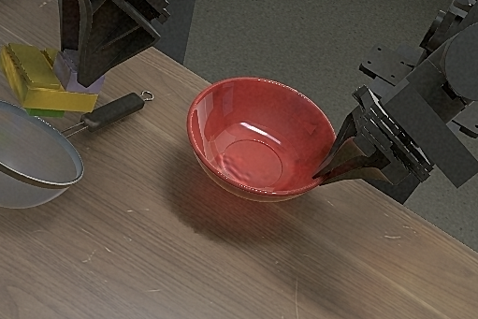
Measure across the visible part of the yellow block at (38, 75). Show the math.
Actual span ≈ 7.4 cm
Opposite edges: (11, 43), (68, 111)
Apparent span = √((68 − 11)² + (111 − 43)²) = 89 px
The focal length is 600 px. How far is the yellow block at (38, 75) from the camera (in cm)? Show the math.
Distance from the camera = focal length × actual span / apparent span = 600 × 7.4 / 89 = 49.9 cm
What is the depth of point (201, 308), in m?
0.60
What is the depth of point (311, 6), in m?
2.39
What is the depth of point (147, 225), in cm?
64.1
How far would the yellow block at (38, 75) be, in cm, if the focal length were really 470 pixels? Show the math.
Distance from the camera = focal length × actual span / apparent span = 470 × 7.4 / 89 = 39.1 cm
